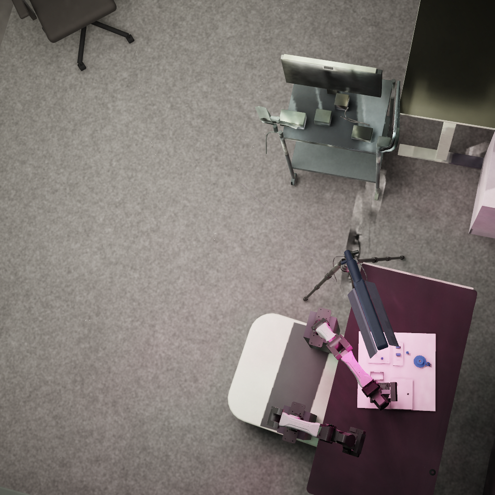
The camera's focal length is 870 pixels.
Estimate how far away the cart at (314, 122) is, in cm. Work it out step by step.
Real size: about 75.3 cm
Edges: (257, 112), (398, 138)
Size in the image = sqrt((398 - 257)^2 + (138 - 112)^2) = 143 px
Distance from the camera = focal length * real size / size in the image = 870 * 75.3 / 143 = 458.1 cm
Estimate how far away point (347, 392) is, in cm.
437.4
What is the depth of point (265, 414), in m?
4.960
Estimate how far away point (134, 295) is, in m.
5.526
